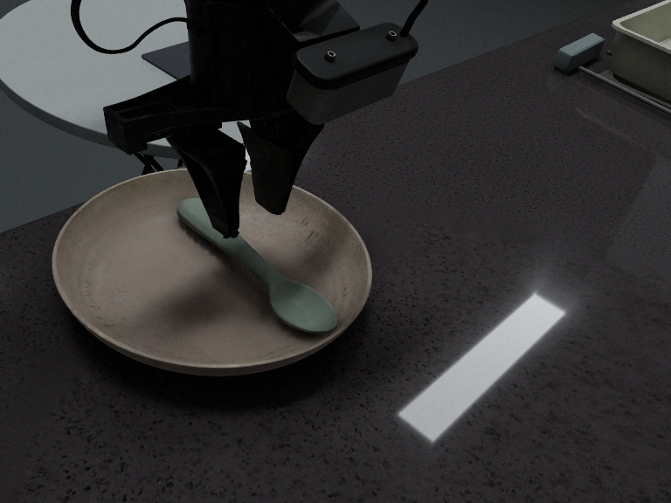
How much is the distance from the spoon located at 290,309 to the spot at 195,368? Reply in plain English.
About 3.5 in.

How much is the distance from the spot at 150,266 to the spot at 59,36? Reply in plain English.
About 28.6 in.

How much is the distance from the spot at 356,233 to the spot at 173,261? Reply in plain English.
About 4.9 in.

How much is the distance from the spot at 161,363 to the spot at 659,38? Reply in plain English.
About 36.0 in.

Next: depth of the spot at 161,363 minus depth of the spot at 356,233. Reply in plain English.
Something like -4.5 in.

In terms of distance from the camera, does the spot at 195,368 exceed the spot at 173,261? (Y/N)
N.

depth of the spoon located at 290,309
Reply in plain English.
About 17.4 in from the camera.

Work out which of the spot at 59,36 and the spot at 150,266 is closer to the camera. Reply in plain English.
Closer: the spot at 150,266

